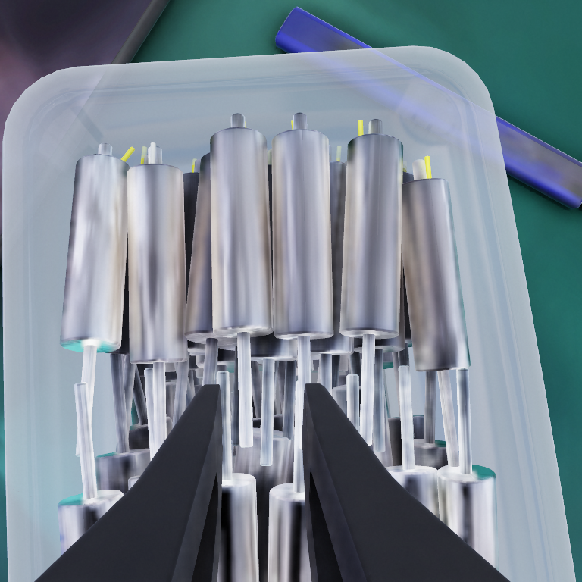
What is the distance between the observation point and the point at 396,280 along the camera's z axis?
155 mm

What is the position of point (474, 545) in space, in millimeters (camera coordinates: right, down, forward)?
(44, 62, 154)

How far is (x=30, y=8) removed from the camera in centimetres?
22.6

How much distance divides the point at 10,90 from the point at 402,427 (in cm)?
17.2

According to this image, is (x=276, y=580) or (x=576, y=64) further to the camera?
(x=576, y=64)

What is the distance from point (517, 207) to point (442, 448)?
0.351 feet

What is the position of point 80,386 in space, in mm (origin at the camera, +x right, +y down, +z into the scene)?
(-49, 22, 148)

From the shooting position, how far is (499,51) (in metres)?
0.247

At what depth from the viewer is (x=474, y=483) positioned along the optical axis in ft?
0.505

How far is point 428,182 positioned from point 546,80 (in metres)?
0.113

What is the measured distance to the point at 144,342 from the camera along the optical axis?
0.156 meters

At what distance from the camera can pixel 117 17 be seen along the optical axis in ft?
0.746

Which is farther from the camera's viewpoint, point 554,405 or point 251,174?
point 554,405

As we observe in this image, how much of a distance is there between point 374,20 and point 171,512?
223 millimetres

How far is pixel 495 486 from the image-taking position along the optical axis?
0.158 metres

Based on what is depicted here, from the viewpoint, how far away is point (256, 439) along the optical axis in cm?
16.5

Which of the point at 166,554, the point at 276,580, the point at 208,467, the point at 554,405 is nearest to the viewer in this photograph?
the point at 166,554
